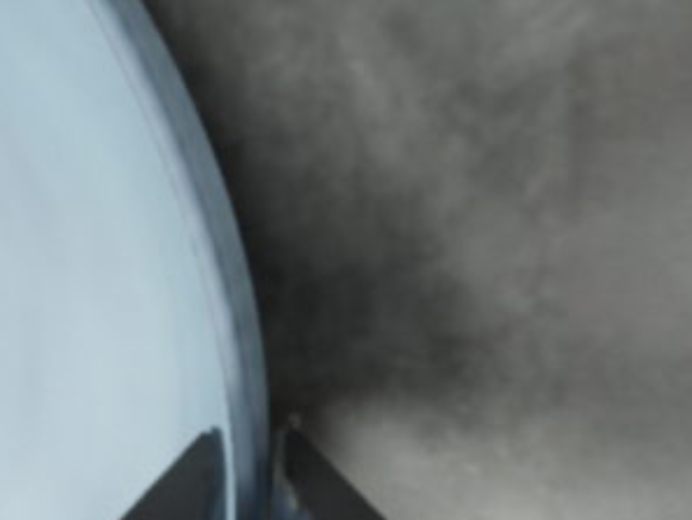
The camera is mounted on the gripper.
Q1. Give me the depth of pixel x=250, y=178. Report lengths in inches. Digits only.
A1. 5.4

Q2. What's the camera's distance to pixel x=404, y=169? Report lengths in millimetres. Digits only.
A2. 127

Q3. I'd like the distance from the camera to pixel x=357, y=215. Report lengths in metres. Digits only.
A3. 0.132

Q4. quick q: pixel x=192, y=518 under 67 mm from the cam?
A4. No

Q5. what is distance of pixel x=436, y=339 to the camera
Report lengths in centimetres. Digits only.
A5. 13.2

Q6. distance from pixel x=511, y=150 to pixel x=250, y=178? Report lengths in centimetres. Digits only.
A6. 3.7

